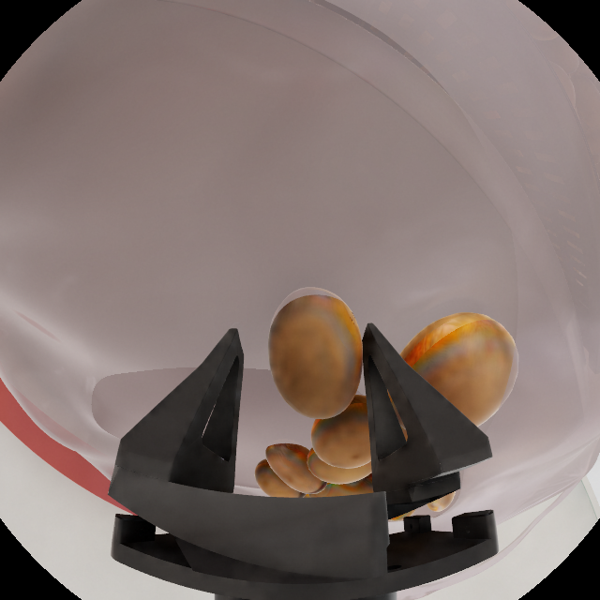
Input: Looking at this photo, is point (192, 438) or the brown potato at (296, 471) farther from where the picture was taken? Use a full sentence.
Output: Between point (192, 438) and the brown potato at (296, 471), the greater distance from the camera belongs to the brown potato at (296, 471).
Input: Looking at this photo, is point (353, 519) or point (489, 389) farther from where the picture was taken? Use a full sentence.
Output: Between point (353, 519) and point (489, 389), the greater distance from the camera belongs to point (489, 389).
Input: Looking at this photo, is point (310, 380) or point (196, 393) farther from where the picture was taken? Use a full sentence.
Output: Between point (310, 380) and point (196, 393), the greater distance from the camera belongs to point (310, 380).
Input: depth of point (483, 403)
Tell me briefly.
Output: Point (483, 403) sits 85 mm from the camera.
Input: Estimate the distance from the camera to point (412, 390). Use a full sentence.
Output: The distance between the camera and point (412, 390) comes out to 72 mm.
